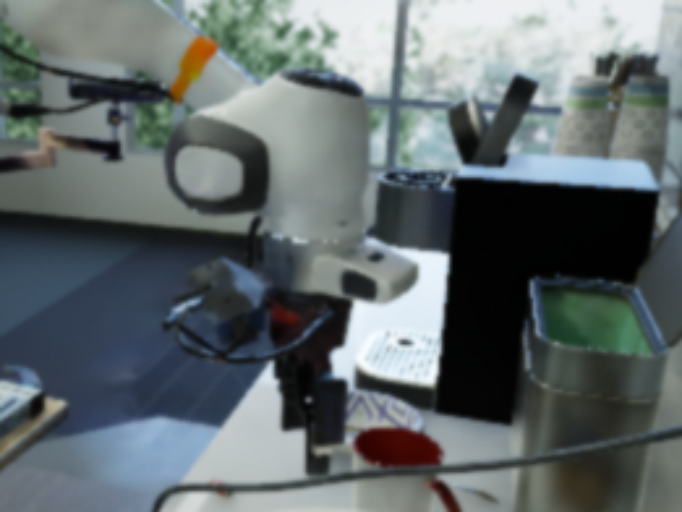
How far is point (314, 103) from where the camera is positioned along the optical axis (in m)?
0.70

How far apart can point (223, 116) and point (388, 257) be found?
18.2 cm

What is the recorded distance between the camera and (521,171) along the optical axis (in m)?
1.21

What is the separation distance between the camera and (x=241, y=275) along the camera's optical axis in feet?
2.52

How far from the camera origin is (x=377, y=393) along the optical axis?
120.7 cm

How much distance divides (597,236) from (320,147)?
0.54m

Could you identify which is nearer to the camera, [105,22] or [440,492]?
[105,22]

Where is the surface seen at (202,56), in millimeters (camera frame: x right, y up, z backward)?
(-135, 193, -845)

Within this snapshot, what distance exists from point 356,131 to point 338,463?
1.688 ft

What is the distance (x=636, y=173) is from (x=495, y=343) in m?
0.28

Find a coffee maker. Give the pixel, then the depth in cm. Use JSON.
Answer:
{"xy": [489, 231], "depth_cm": 116.6}

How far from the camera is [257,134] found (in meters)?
0.72

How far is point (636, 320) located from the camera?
1069 mm

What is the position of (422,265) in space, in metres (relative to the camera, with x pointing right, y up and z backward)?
(0.161, -0.020, -1.940)

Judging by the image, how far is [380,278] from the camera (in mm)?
720

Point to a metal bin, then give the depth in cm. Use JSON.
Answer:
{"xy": [612, 364], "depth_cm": 92.8}

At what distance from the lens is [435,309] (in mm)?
1668
